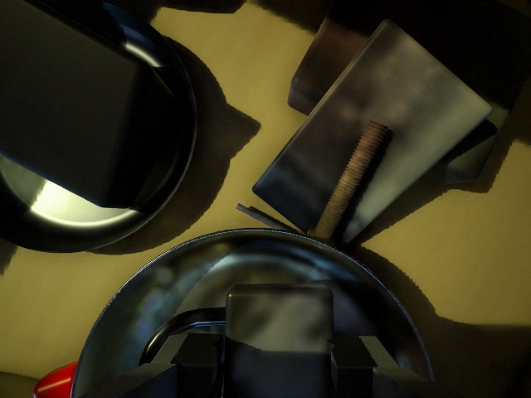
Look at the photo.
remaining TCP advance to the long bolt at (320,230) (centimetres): 2.3
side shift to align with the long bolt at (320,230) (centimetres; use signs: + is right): 1.9
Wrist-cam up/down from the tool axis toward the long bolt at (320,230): up
